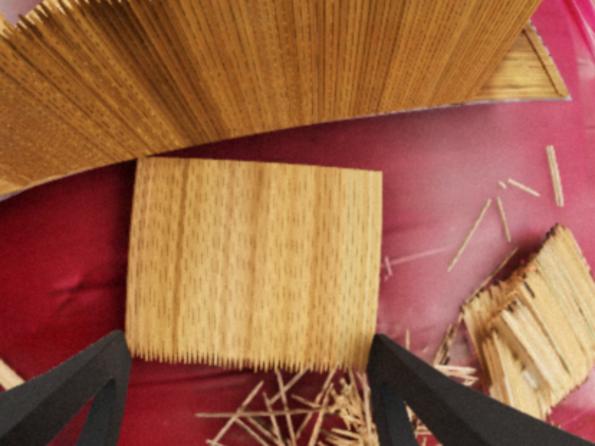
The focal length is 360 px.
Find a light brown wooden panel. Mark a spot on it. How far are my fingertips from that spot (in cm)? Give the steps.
Where the fingertips would meet: at (248, 352), depth ~ 10.5 cm
Light brown wooden panel: at (223, 259), depth ~ 10.8 cm
Ahead = object depth - fingertip depth = 10.8 - 10.5 = 0.3 cm
Right of the fingertips ~ -0.7 cm
Down from the fingertips ~ -2.8 cm
Straight-line distance = sqrt(ahead**2 + right**2 + down**2) = sqrt(0.3**2 + (-0.7)**2 + (-2.8)**2) = 2.9 cm
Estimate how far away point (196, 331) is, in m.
0.106
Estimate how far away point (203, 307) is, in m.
0.106
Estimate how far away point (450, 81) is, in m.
0.091
